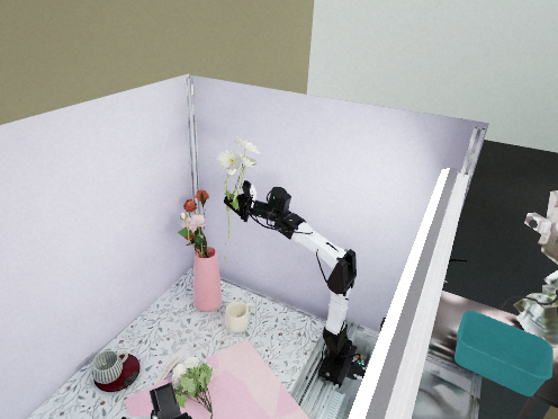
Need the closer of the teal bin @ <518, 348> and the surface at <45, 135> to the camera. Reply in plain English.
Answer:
Should be the surface at <45, 135>.
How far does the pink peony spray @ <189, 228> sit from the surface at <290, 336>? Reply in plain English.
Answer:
Roughly 0.60 m in a straight line.
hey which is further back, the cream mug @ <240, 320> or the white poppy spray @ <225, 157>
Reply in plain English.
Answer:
The cream mug is farther.
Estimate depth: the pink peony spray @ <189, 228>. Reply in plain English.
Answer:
Estimated at 1.58 m.
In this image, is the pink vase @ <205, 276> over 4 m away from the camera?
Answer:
No.
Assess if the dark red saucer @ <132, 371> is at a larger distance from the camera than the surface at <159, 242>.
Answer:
No.
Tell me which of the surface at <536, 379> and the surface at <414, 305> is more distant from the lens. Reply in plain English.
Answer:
That would be the surface at <536, 379>.
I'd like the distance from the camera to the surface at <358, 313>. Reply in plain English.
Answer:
Somewhere near 1.72 m.
